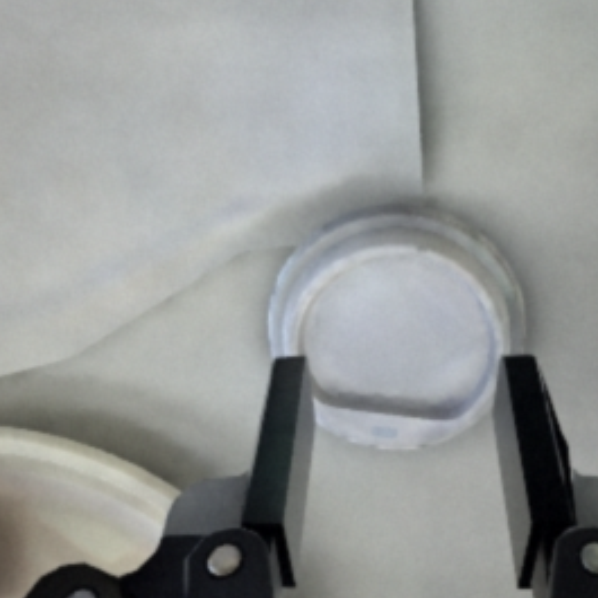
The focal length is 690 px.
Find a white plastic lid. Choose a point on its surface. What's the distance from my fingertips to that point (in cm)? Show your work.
Where the fingertips would meet: pixel (408, 384), depth: about 13.9 cm
White plastic lid: pixel (418, 368), depth: about 23.8 cm
Forward = object depth - fingertip depth = 23.8 - 13.9 = 9.9 cm
Right of the fingertips: about 0.5 cm
Down from the fingertips: about 0.5 cm
Straight-line distance = sqrt(forward^2 + right^2 + down^2) = sqrt(9.9^2 + 0.5^2 + 0.5^2) = 9.9 cm
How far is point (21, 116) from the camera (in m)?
0.227
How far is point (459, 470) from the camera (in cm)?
26.7
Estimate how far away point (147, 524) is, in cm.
26.4
